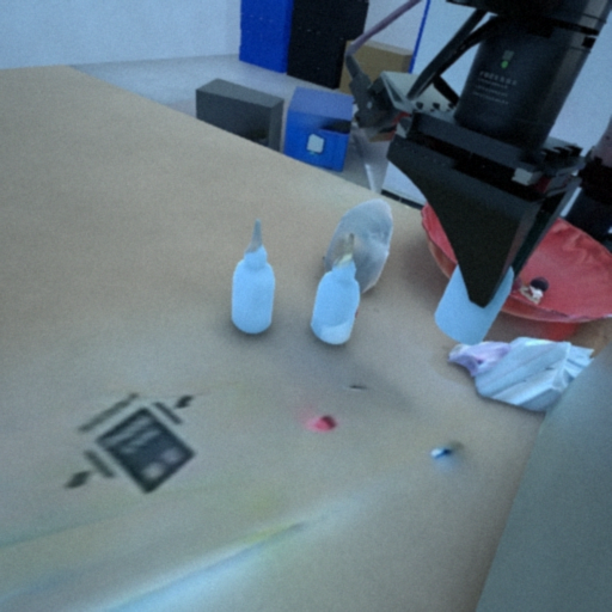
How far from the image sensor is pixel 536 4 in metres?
0.18

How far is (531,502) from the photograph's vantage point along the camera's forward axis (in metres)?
0.27

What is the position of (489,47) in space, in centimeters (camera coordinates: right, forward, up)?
(10.0, 22.9, 14.1)

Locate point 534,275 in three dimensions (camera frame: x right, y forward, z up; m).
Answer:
(0.293, 0.539, 0.039)

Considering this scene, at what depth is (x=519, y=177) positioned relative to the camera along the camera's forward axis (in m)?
0.23

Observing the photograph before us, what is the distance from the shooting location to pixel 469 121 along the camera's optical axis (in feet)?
0.81

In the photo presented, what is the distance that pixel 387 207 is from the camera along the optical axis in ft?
1.70

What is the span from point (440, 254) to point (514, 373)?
0.512 ft

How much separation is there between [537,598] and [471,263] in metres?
0.18

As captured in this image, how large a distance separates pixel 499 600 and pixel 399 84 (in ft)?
1.03

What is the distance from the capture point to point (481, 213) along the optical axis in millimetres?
249

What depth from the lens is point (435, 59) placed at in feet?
0.69

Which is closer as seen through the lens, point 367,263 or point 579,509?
point 579,509

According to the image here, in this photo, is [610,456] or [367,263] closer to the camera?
[610,456]

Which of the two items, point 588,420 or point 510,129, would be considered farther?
point 588,420

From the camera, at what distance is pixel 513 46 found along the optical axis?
218 millimetres

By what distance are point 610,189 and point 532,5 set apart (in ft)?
1.64

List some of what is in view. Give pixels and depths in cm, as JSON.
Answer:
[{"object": "crumpled cloth", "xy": [528, 384], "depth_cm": 36.5}, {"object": "bottle", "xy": [335, 318], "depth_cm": 37.9}, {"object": "crumpled pale lavender scrap", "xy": [482, 357], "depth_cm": 39.0}]
